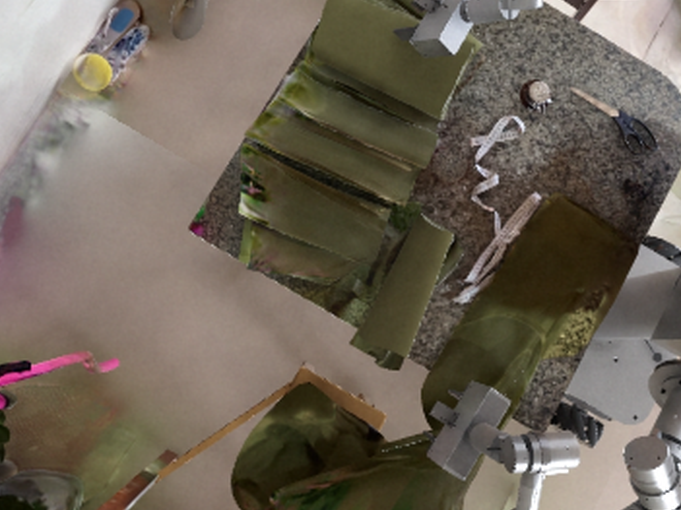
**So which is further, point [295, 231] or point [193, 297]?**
Point [193, 297]

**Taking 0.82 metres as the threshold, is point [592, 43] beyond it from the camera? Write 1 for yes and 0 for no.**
1

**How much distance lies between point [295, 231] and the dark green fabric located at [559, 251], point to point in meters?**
Roughly 0.59 metres

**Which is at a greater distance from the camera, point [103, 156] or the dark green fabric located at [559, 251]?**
Point [103, 156]

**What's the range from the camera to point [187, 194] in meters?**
Roughly 2.24 metres

